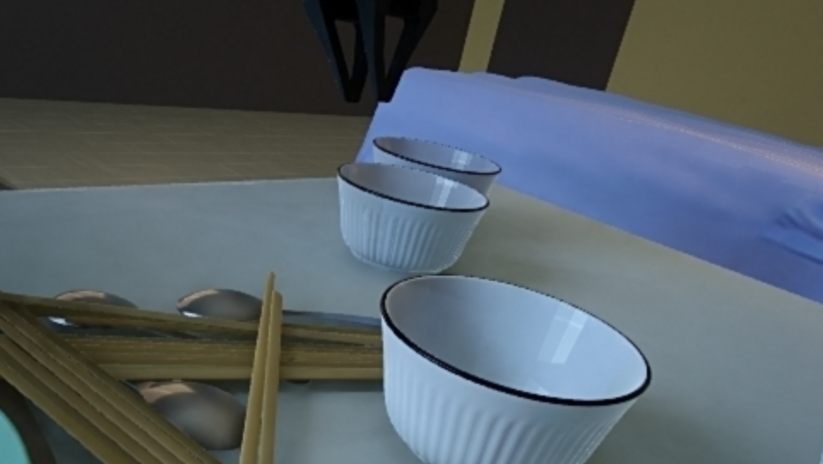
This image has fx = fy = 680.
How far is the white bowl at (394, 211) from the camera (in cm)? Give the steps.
Physical span ~ 9.5 cm
Opposite edges: (340, 208), (472, 234)
Span in pixels = sqrt((472 - 340)**2 + (234 - 208)**2) = 135 px
Distance = focal length * physical span / span in pixels = 680 * 9.5 / 135 = 47.9 cm
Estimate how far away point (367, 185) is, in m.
0.529
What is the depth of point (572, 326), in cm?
32.0
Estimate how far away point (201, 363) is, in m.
0.304
